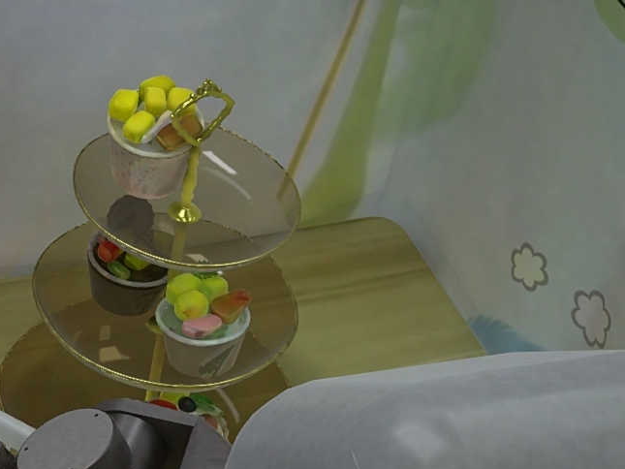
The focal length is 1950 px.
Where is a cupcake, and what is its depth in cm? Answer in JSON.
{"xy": [197, 332], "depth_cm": 137.3}
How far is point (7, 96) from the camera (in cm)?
145.7
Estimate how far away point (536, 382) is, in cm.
58.2
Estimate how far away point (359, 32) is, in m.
1.54
